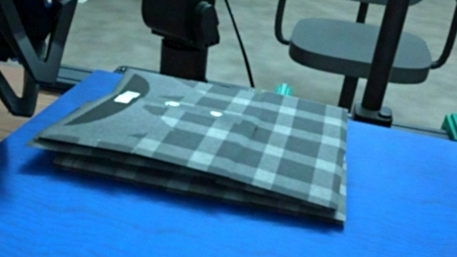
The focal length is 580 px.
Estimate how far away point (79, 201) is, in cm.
38.9
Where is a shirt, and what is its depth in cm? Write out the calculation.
Pixel: (275, 146)
Edges: (69, 113), (345, 165)
Apparent span = √((345 - 69)² + (165 - 113)²) = 281 px
Physical span ≈ 21.4 cm
Distance from the camera = focal length · physical span / apparent span = 580 · 21.4 / 281 = 44.2 cm
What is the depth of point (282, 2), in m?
2.02
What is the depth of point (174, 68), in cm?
73.9
